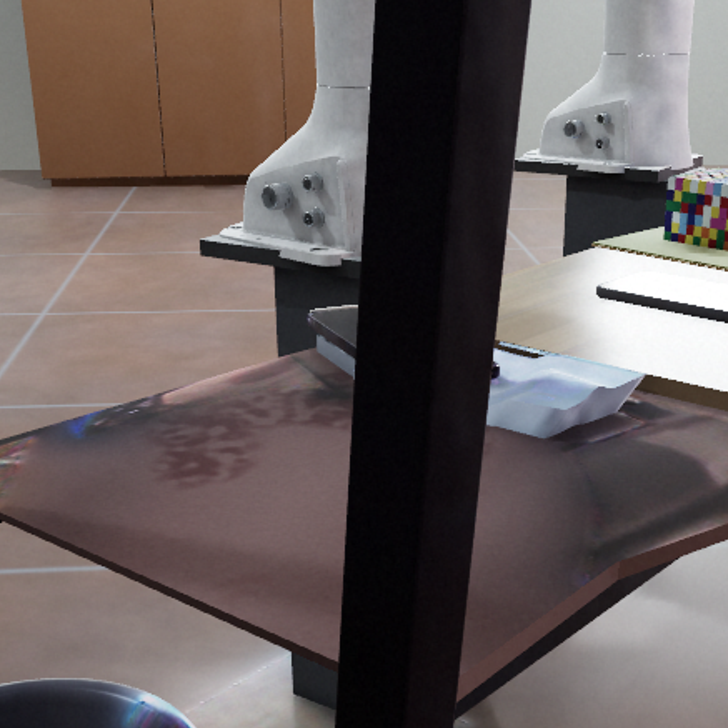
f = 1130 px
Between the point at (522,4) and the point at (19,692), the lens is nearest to the point at (522,4).
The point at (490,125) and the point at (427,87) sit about 19 mm from each other.
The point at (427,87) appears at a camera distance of 268 mm.
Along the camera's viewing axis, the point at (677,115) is 1451 mm out.
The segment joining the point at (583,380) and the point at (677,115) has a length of 907 mm.
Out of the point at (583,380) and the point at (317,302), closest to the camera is the point at (583,380).
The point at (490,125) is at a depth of 276 mm.
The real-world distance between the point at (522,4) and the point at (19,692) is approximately 974 mm.
